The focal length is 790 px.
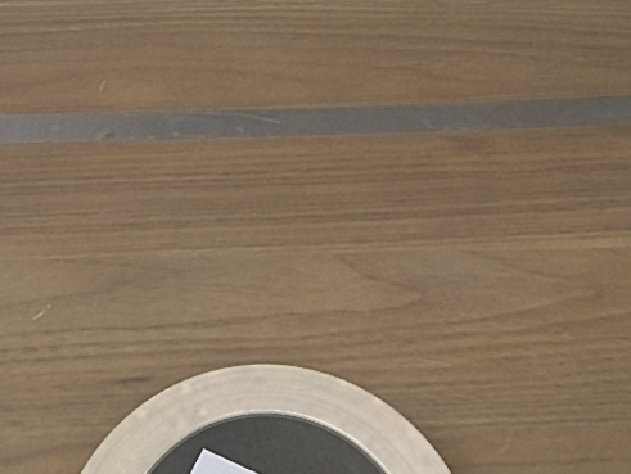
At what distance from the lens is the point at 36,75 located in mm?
390

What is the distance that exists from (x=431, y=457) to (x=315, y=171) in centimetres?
16.3

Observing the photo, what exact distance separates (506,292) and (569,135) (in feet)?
0.331

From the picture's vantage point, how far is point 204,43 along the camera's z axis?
413 millimetres

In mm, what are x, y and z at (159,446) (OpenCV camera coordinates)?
(-46, 61, 229)

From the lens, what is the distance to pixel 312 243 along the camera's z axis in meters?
0.338

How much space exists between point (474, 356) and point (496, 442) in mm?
34

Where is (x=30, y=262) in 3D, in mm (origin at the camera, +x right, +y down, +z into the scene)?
(-120, 11, 322)

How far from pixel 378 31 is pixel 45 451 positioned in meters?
0.274

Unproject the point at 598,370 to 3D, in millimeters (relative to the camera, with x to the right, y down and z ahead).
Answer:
(106, 51, 311)

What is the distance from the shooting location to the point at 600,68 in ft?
1.370

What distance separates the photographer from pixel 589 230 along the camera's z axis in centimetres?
35.2

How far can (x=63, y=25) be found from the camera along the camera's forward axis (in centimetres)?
41.5

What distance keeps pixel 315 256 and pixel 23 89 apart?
175 millimetres

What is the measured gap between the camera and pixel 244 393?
0.241 m

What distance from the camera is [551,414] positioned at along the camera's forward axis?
0.979 feet

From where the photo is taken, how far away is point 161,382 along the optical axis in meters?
0.294
